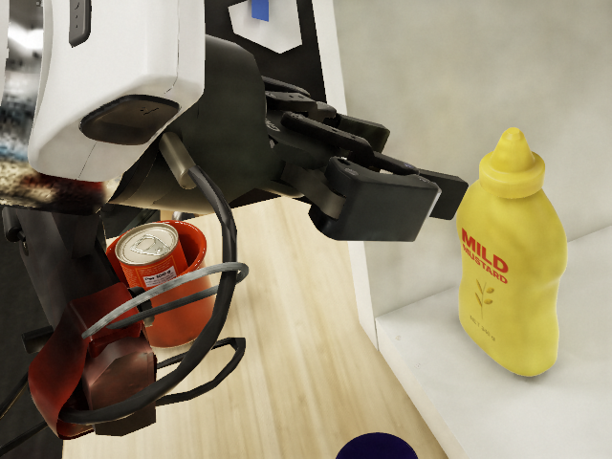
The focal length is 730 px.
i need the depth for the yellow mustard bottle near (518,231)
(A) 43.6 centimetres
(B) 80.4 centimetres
(A)
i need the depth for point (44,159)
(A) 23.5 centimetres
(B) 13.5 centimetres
(A)
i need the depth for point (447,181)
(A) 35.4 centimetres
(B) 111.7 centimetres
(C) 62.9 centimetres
(A)
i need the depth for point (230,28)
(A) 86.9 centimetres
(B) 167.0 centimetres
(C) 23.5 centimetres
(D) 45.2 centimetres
(A)
